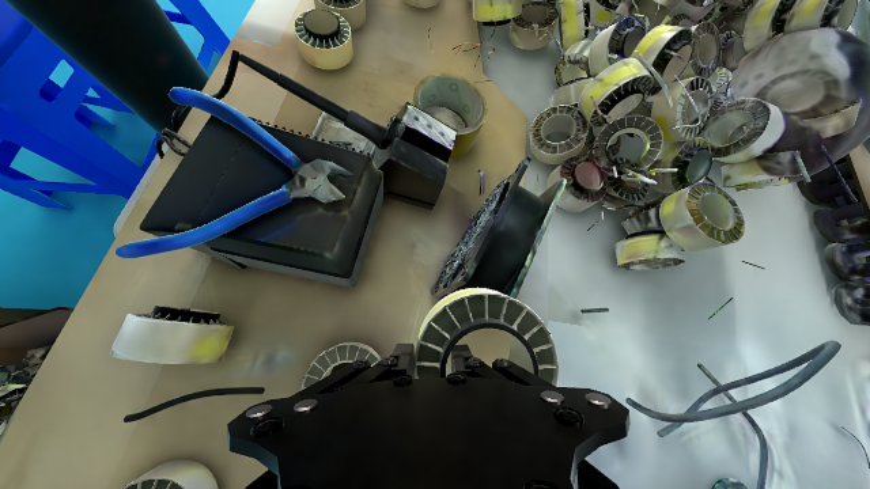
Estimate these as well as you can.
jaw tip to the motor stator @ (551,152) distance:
311 mm
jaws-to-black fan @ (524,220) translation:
Right: 68 mm, up: 79 mm, forward: 66 mm
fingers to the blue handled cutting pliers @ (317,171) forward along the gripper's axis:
76 mm
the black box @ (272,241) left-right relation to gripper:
Left
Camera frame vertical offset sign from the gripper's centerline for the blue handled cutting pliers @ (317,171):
Up
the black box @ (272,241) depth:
205 mm
